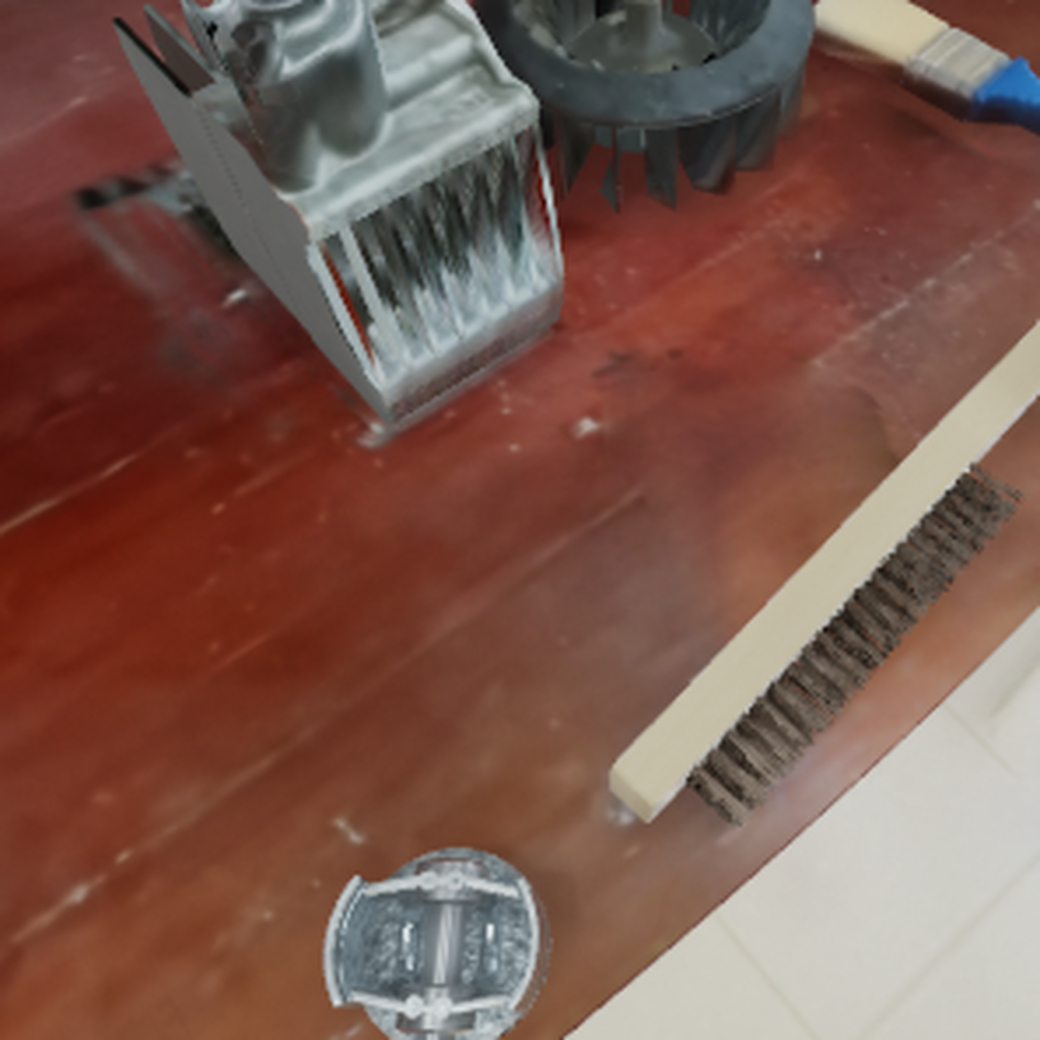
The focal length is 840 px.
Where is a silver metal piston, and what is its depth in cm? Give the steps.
Location: (435, 996)
Endpoints: (380, 882), (507, 1032)
Apparent size = √((507 - 380)² + (1032 - 882)²) = 197 px
Physical size ≈ 4.9 cm
Depth = focal length · physical size / apparent size = 840 · 4.9 / 197 = 20.9 cm
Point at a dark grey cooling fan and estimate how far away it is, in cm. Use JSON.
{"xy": [558, 33], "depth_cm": 34.0}
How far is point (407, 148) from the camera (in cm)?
22.5
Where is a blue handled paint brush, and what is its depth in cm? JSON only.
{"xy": [943, 68], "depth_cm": 36.4}
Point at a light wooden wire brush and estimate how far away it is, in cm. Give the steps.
Location: (765, 642)
Endpoints: (826, 543), (916, 626)
Apparent size = √((916 - 826)² + (626 - 543)²) = 122 px
Physical size ≈ 3.7 cm
Depth = focal length · physical size / apparent size = 840 · 3.7 / 122 = 25.5 cm
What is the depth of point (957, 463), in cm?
26.1
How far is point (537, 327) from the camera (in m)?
0.308
